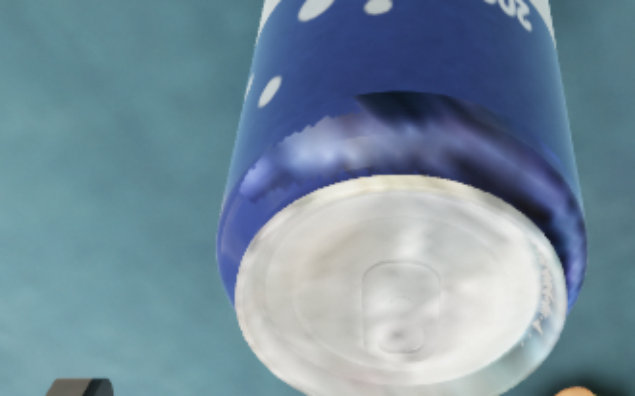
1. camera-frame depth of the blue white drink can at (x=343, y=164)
approximately 16.3cm
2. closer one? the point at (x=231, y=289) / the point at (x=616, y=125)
the point at (x=231, y=289)
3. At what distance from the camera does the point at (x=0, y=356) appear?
approximately 37.2cm
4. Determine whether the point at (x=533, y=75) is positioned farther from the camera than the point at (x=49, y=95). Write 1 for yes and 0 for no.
0
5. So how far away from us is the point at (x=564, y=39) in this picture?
approximately 27.6cm
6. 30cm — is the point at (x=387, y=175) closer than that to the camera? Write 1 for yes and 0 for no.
1
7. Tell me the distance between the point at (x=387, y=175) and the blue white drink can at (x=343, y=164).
approximately 0.8cm
